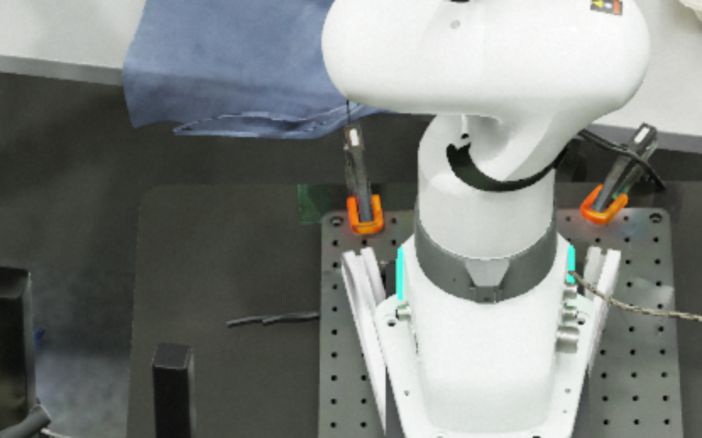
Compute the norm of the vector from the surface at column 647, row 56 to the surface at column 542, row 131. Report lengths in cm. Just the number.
10
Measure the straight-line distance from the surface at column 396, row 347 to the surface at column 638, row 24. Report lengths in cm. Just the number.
41
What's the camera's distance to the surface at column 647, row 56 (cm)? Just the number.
317
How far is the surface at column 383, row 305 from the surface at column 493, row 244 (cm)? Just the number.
19
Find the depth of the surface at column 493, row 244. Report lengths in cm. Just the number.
329
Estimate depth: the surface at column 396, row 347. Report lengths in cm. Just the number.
342
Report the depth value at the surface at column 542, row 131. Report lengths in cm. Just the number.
319
